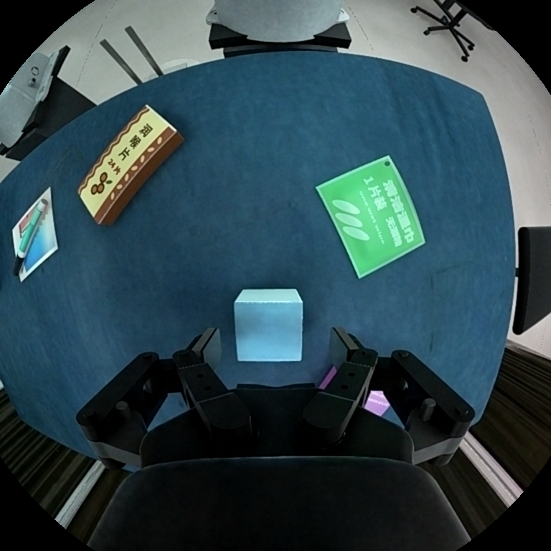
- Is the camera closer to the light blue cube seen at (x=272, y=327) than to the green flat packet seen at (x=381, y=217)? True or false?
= true
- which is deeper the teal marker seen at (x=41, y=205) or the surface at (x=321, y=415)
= teal marker seen at (x=41, y=205)
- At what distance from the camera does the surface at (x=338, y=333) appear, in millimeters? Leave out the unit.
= 132
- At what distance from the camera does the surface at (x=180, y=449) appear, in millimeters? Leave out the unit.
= 46
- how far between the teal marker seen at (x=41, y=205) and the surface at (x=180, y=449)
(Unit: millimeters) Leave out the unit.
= 343
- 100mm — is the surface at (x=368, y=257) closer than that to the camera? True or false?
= false
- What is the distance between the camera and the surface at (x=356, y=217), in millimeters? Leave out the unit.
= 196
